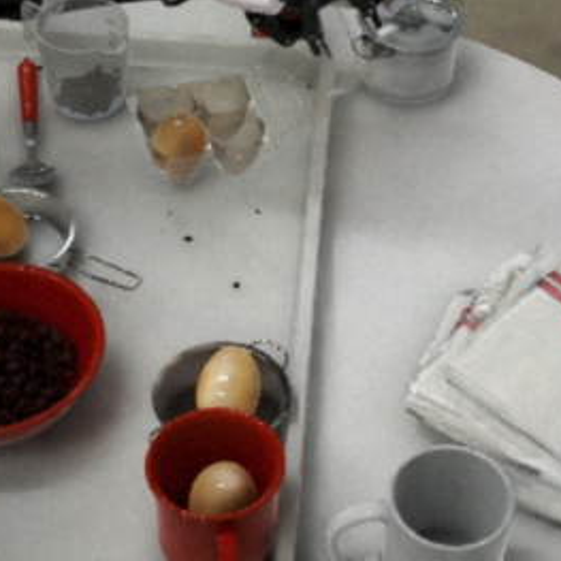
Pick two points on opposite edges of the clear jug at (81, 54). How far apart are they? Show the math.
Real span ~ 7.4 cm
Edges: (40, 53), (127, 57)
Span in the image = sqrt((127 - 40)**2 + (57 - 53)**2) = 87 px
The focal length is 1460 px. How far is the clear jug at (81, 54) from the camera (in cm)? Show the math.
Depth = focal length * real span / span in the image = 1460 * 7.4 / 87 = 124.2 cm
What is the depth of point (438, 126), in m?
1.35
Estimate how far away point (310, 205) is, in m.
1.22
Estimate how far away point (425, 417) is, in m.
1.06
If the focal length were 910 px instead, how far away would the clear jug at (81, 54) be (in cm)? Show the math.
Depth = focal length * real span / span in the image = 910 * 7.4 / 87 = 77.4 cm
